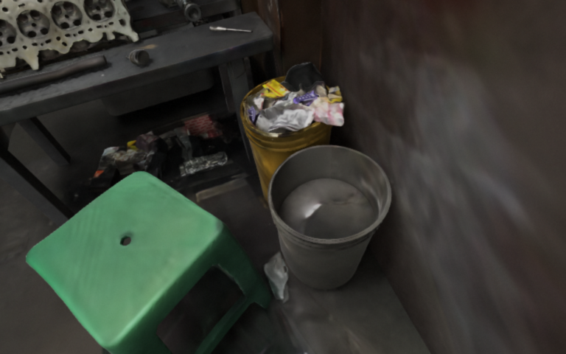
Prompt: please estimate depth for the crumpled bag at (302, 118)
Use metres. No need to be exact. Answer in JSON.
Response: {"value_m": 0.81}

Prompt: Checking: how far is pixel (52, 218) from my camera right now? Use metres. No need to be exact. Answer in JSON.
Response: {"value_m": 1.05}

Prompt: So how far away from us is the green plastic stool at (86, 247) in this picture? Use metres. No need to be exact. Answer in JSON.
Response: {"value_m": 0.62}

Prompt: Which lies at a shorter distance from the camera: the pink wrapper at (334, 114) or pixel (507, 307)? Answer in JSON.
Response: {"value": "pixel (507, 307)"}

Prompt: Looking at this photo, what's the depth of pixel (22, 148)? Use metres. No need to be exact. Answer in JSON.
Response: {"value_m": 1.43}

Prompt: Estimate the camera's range to pixel (469, 217). Use metres. No need to be exact. Answer in JSON.
Response: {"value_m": 0.54}

Prompt: Could you work out the distance between the crumpled bag at (302, 118) and the pink wrapper at (334, 114)? Use metres. No need to be exact. Answer in JSON.
Response: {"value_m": 0.08}

Prompt: What is the depth value of pixel (312, 267)? Use metres. No need to be exact. Answer in JSON.
Response: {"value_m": 0.81}

